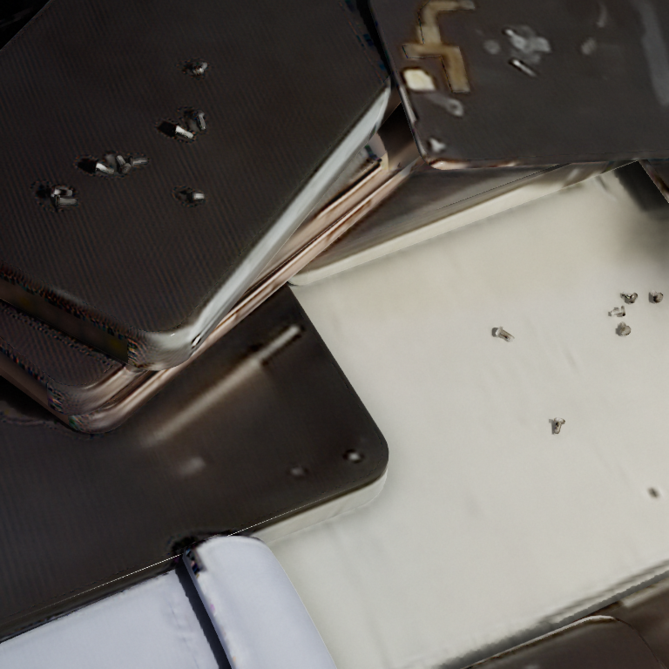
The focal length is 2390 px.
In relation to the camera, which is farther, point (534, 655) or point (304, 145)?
point (304, 145)

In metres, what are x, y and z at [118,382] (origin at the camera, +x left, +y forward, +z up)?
(0.045, 0.497, -0.010)

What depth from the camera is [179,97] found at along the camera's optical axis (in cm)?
52.8

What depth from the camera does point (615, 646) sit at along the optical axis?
0.475 meters

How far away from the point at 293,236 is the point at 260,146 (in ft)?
0.068

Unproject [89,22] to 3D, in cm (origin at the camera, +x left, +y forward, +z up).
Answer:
(5.5, 54.1, 7.1)

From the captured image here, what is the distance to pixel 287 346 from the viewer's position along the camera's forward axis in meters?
0.524

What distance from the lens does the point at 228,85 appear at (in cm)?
53.1

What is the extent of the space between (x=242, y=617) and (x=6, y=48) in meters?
0.144

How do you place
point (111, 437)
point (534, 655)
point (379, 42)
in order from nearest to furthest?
point (534, 655) < point (111, 437) < point (379, 42)

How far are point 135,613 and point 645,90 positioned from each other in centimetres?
17.0

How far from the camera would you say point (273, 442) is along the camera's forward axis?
1.665 ft

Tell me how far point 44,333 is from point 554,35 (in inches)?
5.50

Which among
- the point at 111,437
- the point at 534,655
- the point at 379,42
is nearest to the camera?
the point at 534,655

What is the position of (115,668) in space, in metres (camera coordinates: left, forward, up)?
(0.044, 0.476, -0.066)

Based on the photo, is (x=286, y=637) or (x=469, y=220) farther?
(x=469, y=220)

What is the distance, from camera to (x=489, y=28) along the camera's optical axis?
54.6 centimetres

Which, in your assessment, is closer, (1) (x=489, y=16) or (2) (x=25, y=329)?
(2) (x=25, y=329)

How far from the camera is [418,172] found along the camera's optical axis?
559mm

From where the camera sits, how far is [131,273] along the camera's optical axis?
495 mm

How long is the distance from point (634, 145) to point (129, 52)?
115 millimetres

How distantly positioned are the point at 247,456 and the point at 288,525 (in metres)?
0.017

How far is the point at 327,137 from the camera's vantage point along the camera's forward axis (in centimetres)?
52.2
